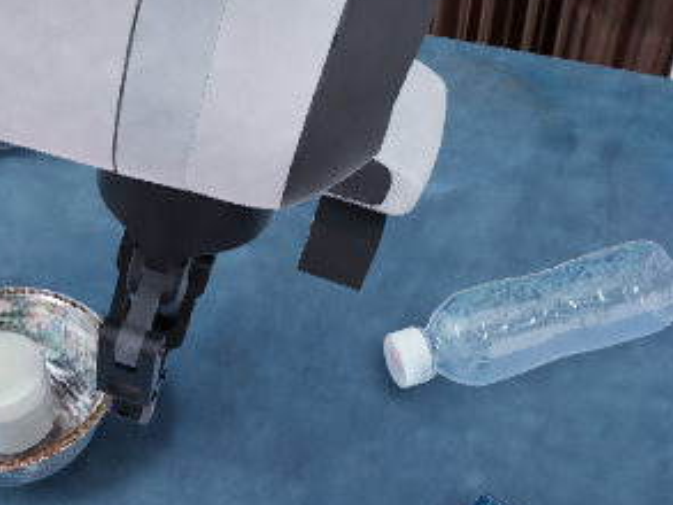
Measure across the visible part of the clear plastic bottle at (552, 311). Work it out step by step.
Physical size ~ 5.1 cm
Opposite edges: (540, 271), (566, 355)
Apparent size = sqrt((566 - 540)**2 + (355 - 271)**2) = 88 px
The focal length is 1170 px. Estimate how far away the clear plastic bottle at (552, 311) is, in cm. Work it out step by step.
Depth = focal length * physical size / apparent size = 1170 * 5.1 / 88 = 67.8 cm
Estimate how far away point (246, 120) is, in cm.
27.9
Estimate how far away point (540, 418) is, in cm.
67.5
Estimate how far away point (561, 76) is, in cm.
87.1
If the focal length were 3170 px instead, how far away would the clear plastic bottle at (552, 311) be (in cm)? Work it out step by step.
Depth = focal length * physical size / apparent size = 3170 * 5.1 / 88 = 183.7 cm
